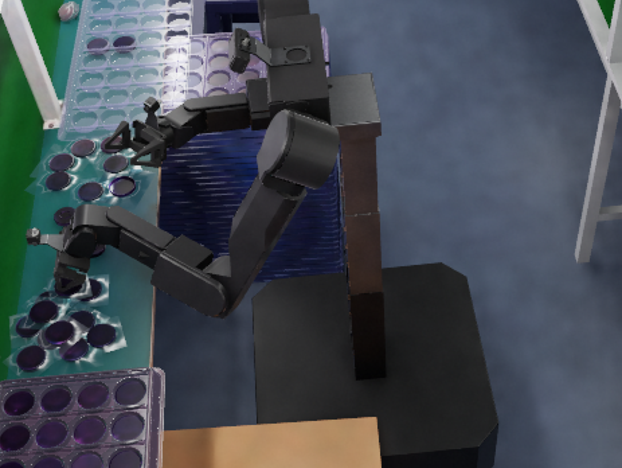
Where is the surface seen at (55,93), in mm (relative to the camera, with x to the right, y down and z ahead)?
(-678, -372, 2733)

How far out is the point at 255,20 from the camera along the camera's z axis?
3.871 m

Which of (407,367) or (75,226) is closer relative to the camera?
(75,226)

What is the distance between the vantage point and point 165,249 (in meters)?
2.035

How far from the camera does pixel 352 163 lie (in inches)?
82.04

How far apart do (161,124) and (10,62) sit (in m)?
0.719

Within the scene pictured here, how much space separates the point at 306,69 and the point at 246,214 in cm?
29.6

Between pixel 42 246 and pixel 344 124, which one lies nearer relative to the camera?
pixel 344 124

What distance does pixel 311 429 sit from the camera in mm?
2525

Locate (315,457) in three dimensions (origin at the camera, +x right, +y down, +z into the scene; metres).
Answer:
(0.010, 0.546, 2.470)

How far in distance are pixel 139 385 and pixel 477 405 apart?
0.949 m

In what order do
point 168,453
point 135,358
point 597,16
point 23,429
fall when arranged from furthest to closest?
point 597,16 > point 168,453 > point 135,358 > point 23,429

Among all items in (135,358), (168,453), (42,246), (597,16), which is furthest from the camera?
(597,16)

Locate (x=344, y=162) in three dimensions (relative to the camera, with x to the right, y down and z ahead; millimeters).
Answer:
(68, -146, 2080)

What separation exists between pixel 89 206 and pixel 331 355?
87.3 centimetres

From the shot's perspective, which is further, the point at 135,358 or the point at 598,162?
the point at 598,162

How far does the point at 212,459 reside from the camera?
97.99 inches

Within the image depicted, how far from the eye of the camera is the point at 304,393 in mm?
2627

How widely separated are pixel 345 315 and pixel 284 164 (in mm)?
1048

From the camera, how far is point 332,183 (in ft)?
9.514

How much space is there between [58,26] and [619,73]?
155.4 cm

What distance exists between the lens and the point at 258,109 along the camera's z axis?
7.942 ft

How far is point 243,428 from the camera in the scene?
2.543m
